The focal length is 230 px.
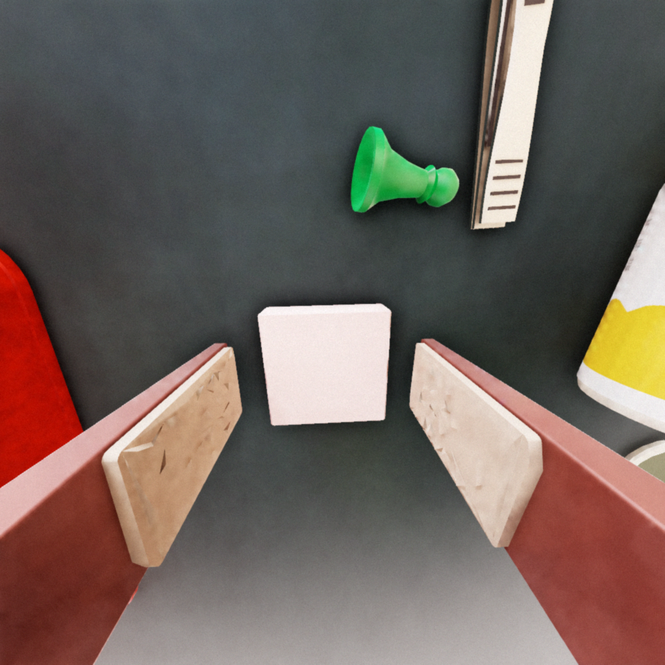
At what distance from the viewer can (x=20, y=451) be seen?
0.218 feet

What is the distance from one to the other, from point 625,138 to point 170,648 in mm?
304

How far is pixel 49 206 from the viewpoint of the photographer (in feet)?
0.206

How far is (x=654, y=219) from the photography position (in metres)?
0.061

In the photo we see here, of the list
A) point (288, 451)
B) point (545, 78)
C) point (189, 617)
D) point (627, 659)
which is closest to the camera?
point (627, 659)

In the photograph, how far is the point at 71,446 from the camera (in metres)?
0.029

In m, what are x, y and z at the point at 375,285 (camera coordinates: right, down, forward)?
(0.014, -0.015, 0.073)

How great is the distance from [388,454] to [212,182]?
4.45 inches

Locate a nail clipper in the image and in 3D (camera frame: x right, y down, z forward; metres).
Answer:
(510,149), at (0.045, -0.046, 0.057)

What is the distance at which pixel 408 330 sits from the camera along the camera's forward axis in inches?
3.09

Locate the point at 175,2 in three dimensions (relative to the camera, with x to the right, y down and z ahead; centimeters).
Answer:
(-3.6, -7.5, 5.2)

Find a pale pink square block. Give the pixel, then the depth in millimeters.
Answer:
(308,382), 70 millimeters

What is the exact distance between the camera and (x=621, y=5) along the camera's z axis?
0.055m

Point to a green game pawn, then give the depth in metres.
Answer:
(384, 174), 0.050 metres

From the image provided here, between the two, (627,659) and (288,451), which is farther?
(288,451)

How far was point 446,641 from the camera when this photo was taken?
14.4 cm

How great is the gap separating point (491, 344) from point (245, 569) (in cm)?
15.5

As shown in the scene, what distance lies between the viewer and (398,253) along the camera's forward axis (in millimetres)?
71

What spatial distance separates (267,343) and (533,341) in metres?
0.093

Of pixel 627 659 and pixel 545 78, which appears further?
pixel 545 78
